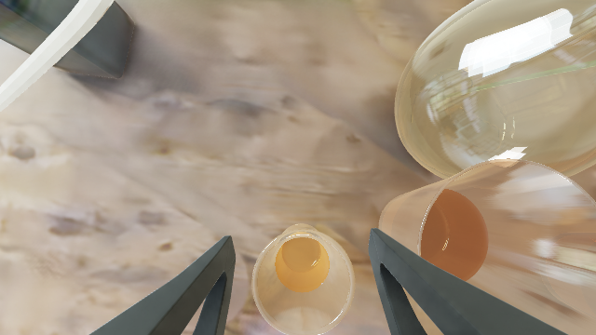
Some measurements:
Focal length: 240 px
From the camera's point of view, how much farther is the shot glass at (303,285) than the white cord at (78,30)?
by 6.4 cm
What is the depth value of the spot at (245,245)?
The spot at (245,245) sits about 17.2 cm away.
please estimate depth for the spot at (426,11)
Somewhere near 19.4 cm.
